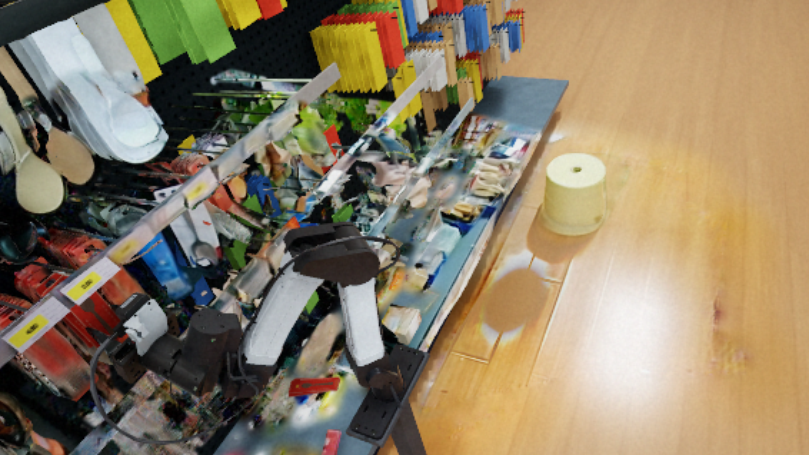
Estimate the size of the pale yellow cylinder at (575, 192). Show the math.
Real size ≈ 32.2 cm
Endpoints: (575, 151), (575, 225)
Apparent size = 225 − 151 = 74 px
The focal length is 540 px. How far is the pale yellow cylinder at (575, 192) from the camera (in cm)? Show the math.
Depth = focal length × real size / apparent size = 540 × 32.2 / 74 = 235.0 cm
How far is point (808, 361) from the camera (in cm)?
168.3
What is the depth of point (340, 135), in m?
1.829
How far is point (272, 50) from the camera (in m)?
1.481
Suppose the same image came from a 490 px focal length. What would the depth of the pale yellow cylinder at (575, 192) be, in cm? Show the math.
Depth = focal length × real size / apparent size = 490 × 32.2 / 74 = 213.2 cm
